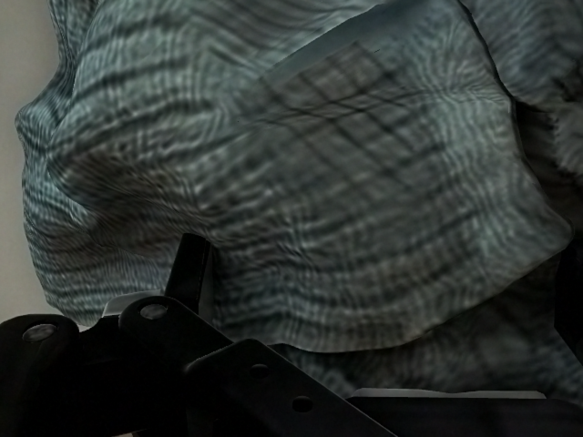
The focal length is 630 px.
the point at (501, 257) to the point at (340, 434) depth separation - 0.062 m.
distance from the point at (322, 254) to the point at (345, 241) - 0.006 m.
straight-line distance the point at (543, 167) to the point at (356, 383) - 0.067 m.
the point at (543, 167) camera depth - 0.146 m.
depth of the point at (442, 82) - 0.147 m.
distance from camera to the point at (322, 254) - 0.136 m.
